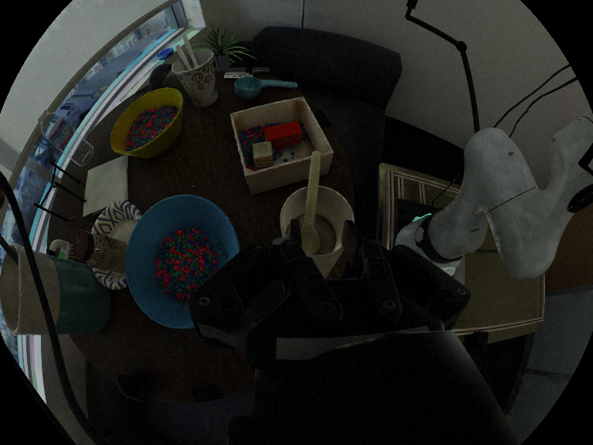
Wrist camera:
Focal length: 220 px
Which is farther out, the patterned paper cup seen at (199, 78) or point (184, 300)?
patterned paper cup seen at (199, 78)

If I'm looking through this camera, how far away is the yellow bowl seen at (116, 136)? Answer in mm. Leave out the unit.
318

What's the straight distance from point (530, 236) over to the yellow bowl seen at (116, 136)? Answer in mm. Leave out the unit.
732

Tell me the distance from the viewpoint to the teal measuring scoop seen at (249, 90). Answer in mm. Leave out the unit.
374

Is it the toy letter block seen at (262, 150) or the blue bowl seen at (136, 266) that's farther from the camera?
toy letter block

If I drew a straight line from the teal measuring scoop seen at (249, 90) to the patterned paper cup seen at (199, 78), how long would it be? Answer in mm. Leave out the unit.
105

